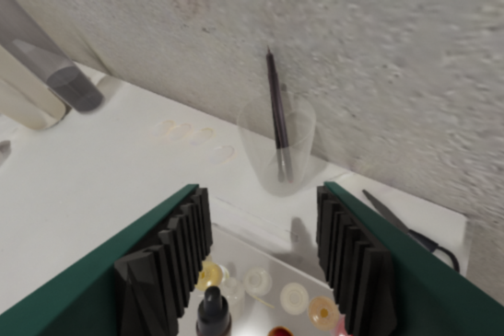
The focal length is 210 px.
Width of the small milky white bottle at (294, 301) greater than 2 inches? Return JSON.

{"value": false}

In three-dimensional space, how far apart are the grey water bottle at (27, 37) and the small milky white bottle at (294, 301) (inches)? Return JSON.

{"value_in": 18.4}

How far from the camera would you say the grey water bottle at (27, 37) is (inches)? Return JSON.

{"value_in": 10.9}

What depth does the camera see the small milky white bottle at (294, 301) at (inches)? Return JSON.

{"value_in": 8.2}

